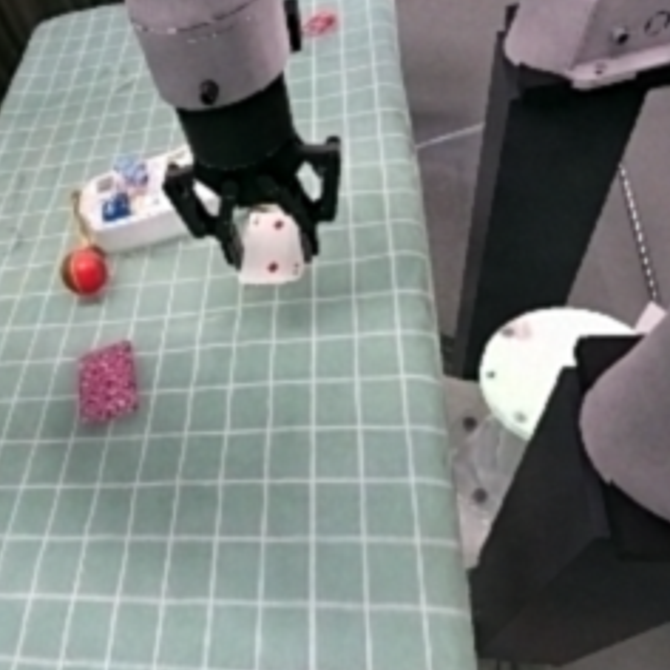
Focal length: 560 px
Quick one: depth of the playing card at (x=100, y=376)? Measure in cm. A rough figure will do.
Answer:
About 52 centimetres.
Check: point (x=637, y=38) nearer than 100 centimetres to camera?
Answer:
yes
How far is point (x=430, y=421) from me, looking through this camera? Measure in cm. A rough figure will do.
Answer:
About 48 centimetres from the camera.
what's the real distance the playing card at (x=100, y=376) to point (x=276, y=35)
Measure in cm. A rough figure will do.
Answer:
approx 34 centimetres
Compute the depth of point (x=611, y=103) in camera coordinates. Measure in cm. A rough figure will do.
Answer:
It's about 72 centimetres away.
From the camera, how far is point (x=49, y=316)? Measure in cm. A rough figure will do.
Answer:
Depth: 58 centimetres.
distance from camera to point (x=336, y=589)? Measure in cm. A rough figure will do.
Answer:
It's 40 centimetres away.
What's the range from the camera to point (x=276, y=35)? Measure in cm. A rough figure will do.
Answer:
34 centimetres or so.
